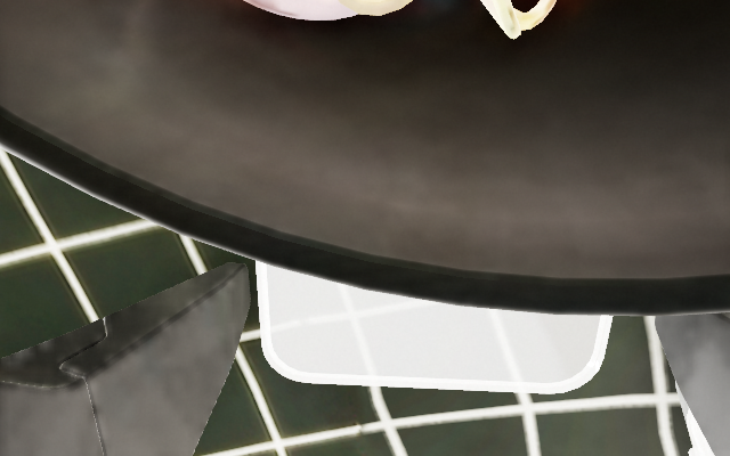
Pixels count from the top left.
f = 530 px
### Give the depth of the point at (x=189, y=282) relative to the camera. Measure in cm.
Estimated at 9.9 cm.

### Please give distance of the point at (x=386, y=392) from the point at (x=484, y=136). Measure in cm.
That's roughly 9.3 cm.

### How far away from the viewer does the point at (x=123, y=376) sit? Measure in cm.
Around 7.1 cm.

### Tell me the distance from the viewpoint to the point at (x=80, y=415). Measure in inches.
Approximately 2.5 in.

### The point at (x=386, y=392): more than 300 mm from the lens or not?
no

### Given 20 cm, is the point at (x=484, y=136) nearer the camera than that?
yes

